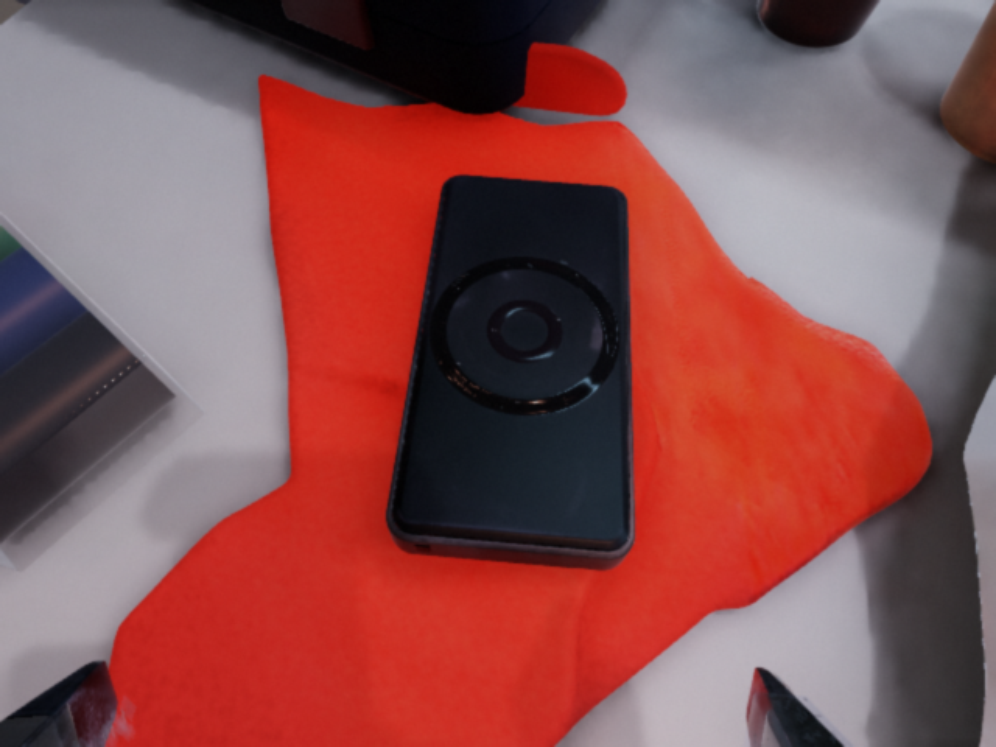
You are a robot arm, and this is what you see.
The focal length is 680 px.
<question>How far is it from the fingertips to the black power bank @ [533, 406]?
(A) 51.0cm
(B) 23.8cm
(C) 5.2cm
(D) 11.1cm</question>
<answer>D</answer>
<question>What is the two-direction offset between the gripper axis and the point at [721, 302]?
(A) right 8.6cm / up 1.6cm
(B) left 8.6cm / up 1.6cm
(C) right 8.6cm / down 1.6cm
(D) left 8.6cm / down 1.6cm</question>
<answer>A</answer>
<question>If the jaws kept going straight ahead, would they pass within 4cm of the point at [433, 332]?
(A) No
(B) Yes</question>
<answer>B</answer>
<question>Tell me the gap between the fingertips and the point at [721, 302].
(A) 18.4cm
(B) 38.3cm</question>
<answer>A</answer>
